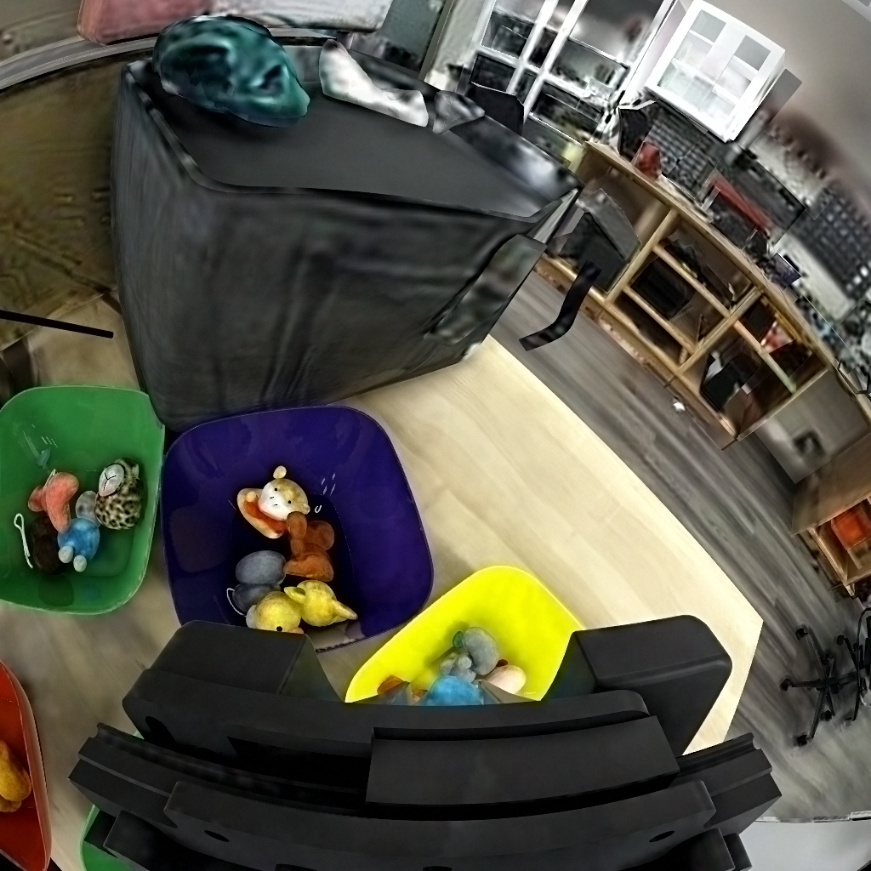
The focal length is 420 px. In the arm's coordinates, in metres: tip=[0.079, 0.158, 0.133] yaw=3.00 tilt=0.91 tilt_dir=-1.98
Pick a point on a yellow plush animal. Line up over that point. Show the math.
Yellow plush animal: at (315, 607)
Going straight down, the gripper lands at: (369, 683)
Offset right in the image ≈ -0.044 m
Offset up in the image ≈ 0.055 m
Image right, in the arm's axes = (cos(yaw), sin(yaw)) = (cos(3.00), sin(3.00)) = (-0.990, 0.141)
Image up, in the arm's axes = (-sin(yaw), cos(yaw)) = (-0.141, -0.990)
Move = offset right × image right + offset up × image up = -0.044 × (-0.990, 0.141) + 0.055 × (-0.141, -0.990) = (0.036, -0.061) m
Goal = tip + move = (0.079, 0.158) + (0.036, -0.061) = (0.115, 0.097) m
Distance to move = √(0.036² + (-0.061)²) = 0.071 m
Lined up before the move (within 0.02 m)? 0.071 ≥ 0.02, so no
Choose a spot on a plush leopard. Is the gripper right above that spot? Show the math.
Plush leopard: at (123, 500)
Going straight down, the gripper lands at: (369, 683)
Offset right in the image ≈ -0.226 m
Offset up in the image ≈ 0.117 m
Image right, in the arm's axes = (cos(yaw), sin(yaw)) = (cos(3.00), sin(3.00)) = (-0.990, 0.141)
Image up, in the arm's axes = (-sin(yaw), cos(yaw)) = (-0.141, -0.990)
Move = offset right × image right + offset up × image up = -0.226 × (-0.990, 0.141) + 0.117 × (-0.141, -0.990) = (0.207, -0.148) m
Goal = tip + move = (0.079, 0.158) + (0.207, -0.148) = (0.286, 0.010) m
Distance to move = √(0.207² + (-0.148)²) = 0.254 m
Lined up (within 0.02 m)? 0.254 ≥ 0.02, so no
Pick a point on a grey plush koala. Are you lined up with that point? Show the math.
Grey plush koala: at (485, 659)
Going straight down, the gripper lands at: (369, 683)
Offset right in the image ≈ 0.095 m
Offset up in the image ≈ 0.022 m
Image right, in the arm's axes = (cos(yaw), sin(yaw)) = (cos(3.00), sin(3.00)) = (-0.990, 0.141)
Image up, in the arm's axes = (-sin(yaw), cos(yaw)) = (-0.141, -0.990)
Move = offset right × image right + offset up × image up = 0.095 × (-0.990, 0.141) + 0.022 × (-0.141, -0.990) = (-0.097, -0.008) m
Goal = tip + move = (0.079, 0.158) + (-0.097, -0.008) = (-0.018, 0.150) m
Distance to move = √((-0.097)² + (-0.008)²) = 0.097 m
Lined up (within 0.02 m)? 0.097 ≥ 0.02, so no
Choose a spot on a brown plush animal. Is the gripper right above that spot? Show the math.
Brown plush animal: at (305, 542)
Going straight down, the gripper lands at: (369, 683)
Offset right in the image ≈ -0.058 m
Offset up in the image ≈ 0.115 m
Image right, in the arm's axes = (cos(yaw), sin(yaw)) = (cos(3.00), sin(3.00)) = (-0.990, 0.141)
Image up, in the arm's axes = (-sin(yaw), cos(yaw)) = (-0.141, -0.990)
Move = offset right × image right + offset up × image up = -0.058 × (-0.990, 0.141) + 0.115 × (-0.141, -0.990) = (0.041, -0.122) m
Goal = tip + move = (0.079, 0.158) + (0.041, -0.122) = (0.120, 0.036) m
Distance to move = √(0.041² + (-0.122)²) = 0.129 m
Lined up (within 0.02 m)? 0.129 ≥ 0.02, so no
